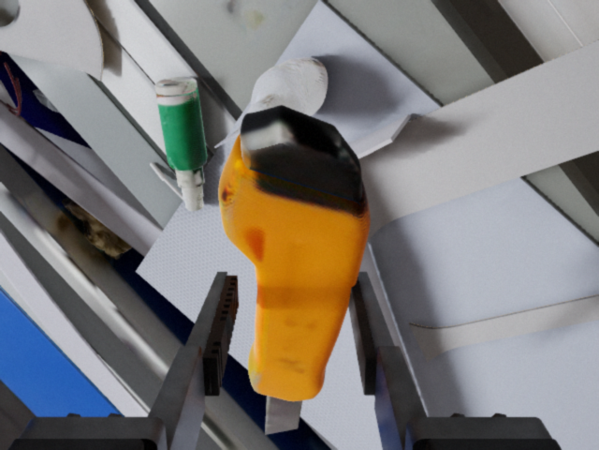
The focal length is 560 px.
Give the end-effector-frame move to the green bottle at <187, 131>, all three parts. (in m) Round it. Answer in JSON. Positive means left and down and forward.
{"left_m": 0.08, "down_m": -0.02, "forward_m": 0.23}
